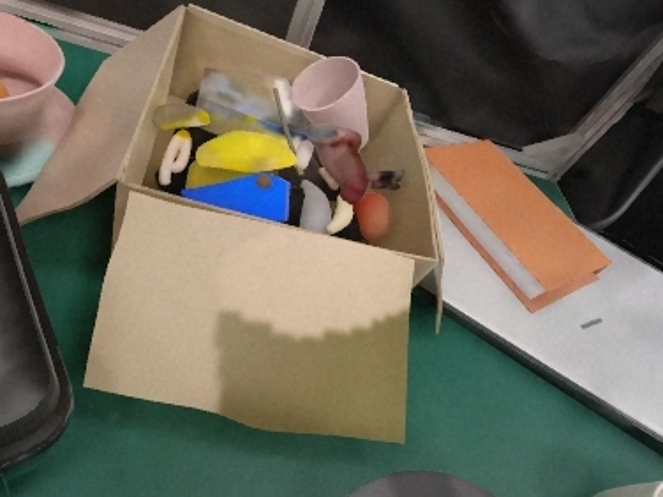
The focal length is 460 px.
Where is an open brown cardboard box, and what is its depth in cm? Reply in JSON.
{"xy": [240, 335], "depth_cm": 30.1}
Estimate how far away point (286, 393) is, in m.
0.306
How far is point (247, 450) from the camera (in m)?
0.336
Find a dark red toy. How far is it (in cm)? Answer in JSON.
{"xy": [335, 140], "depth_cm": 45.7}
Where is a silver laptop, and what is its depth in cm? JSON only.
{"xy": [577, 351], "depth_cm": 49.4}
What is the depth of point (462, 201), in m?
0.570
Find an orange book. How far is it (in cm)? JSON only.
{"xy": [478, 187], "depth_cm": 58.9}
